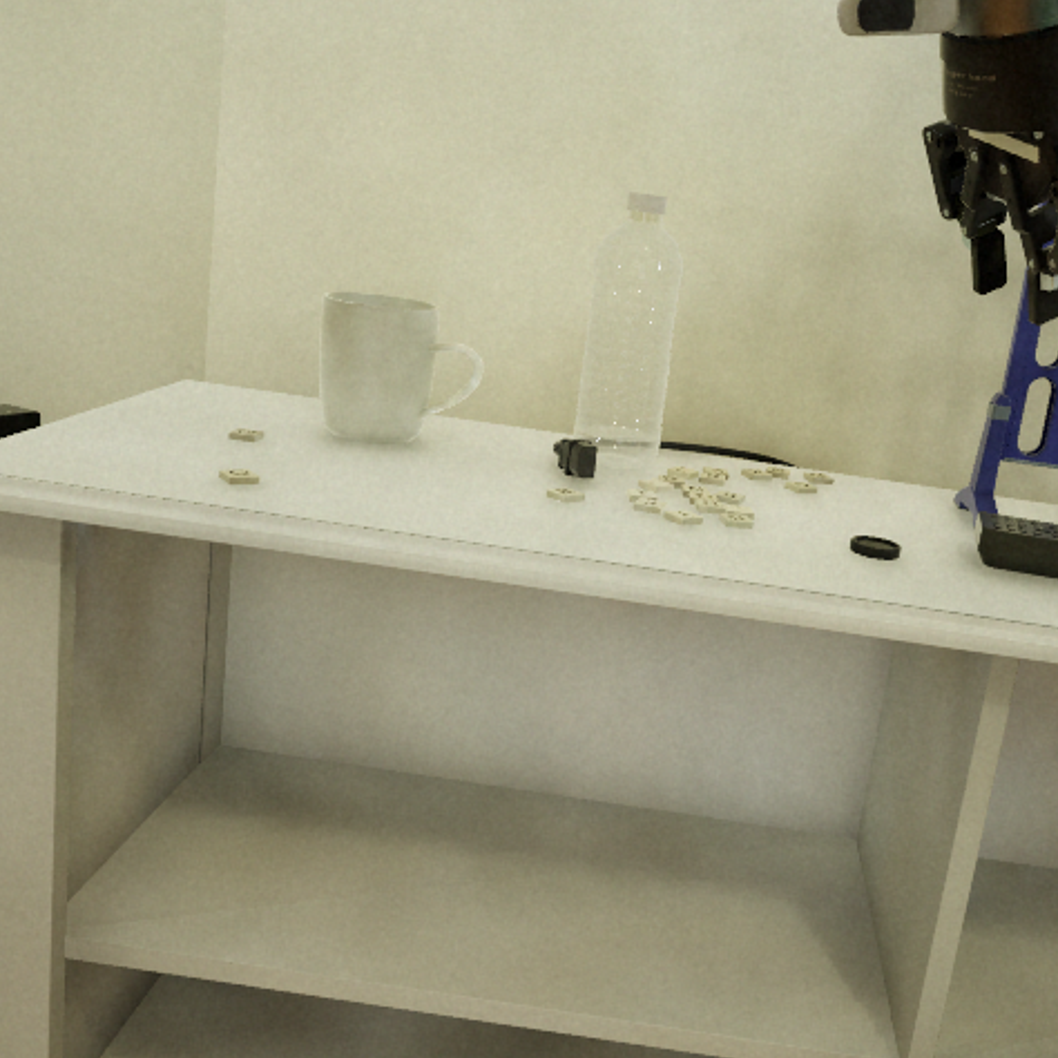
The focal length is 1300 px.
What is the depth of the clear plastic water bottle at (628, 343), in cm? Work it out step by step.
Physical size ≈ 18.4 cm
Opposite edges: (614, 468), (644, 212)
Size in pixels = √((644 - 614)² + (468 - 212)²) = 258 px
Distance = focal length · physical size / size in pixels = 1300 · 18.4 / 258 = 92.7 cm
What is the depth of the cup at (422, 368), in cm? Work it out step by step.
Physical size ≈ 11.5 cm
Opposite edges: (319, 368), (483, 368)
Size in pixels = 483 - 319 = 164 px
Distance = focal length · physical size / size in pixels = 1300 · 11.5 / 164 = 91.2 cm
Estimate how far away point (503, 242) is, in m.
1.10
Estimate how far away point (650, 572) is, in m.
0.71
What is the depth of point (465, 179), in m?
1.09
